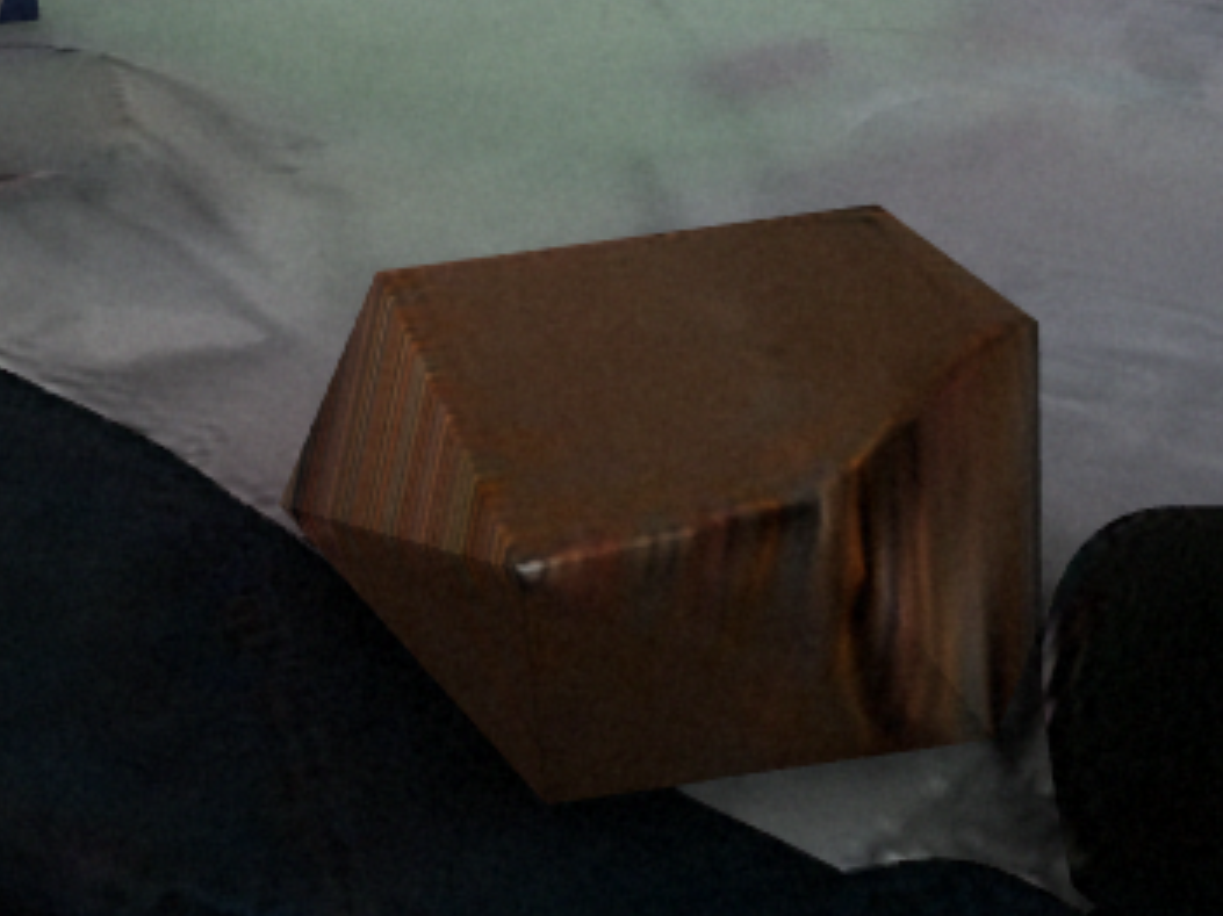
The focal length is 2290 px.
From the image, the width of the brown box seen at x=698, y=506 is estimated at 15.4 centimetres.
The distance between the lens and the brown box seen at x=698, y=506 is 42.0 centimetres.
